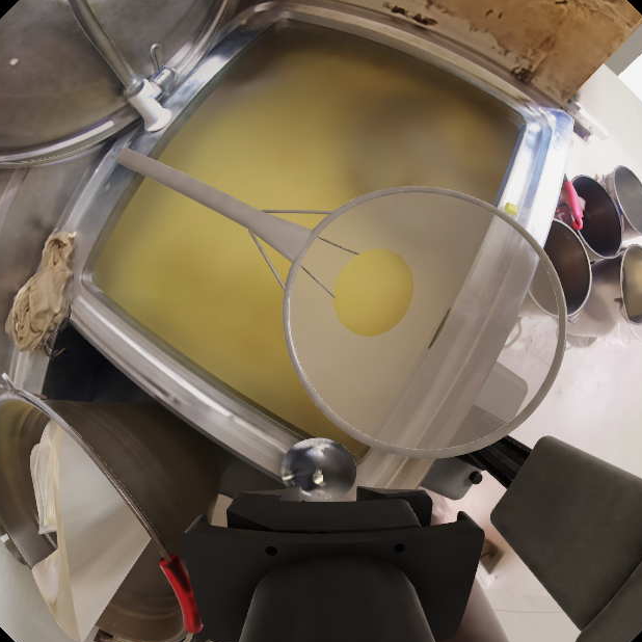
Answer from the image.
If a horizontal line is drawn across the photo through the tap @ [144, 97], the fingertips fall below it.
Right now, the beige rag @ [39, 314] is 39 cm from the gripper tips.
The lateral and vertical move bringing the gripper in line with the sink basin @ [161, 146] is 22 cm left and 35 cm up.
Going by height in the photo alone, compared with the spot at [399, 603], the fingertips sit higher.
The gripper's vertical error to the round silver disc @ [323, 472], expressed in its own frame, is 3 cm down.
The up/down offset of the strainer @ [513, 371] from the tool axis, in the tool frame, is 7 cm up.
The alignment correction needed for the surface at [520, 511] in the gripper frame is 28 cm right and 14 cm down.
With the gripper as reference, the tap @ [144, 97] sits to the left.
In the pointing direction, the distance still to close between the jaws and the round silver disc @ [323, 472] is 12 cm.
